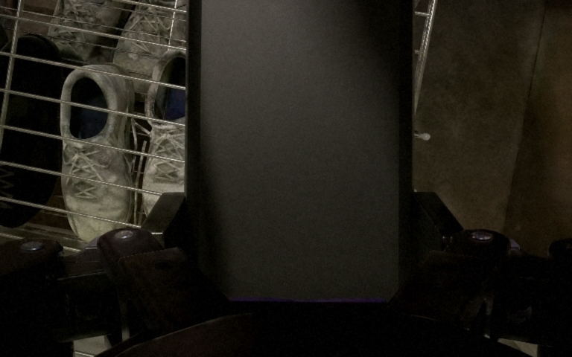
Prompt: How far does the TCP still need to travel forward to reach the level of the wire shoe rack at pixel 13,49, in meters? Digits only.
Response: 0.347

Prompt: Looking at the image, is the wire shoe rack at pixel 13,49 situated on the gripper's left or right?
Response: left

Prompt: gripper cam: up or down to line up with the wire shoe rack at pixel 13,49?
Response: up

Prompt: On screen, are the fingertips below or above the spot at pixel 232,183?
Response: below

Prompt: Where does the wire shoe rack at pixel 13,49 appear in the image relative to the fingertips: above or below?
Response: above

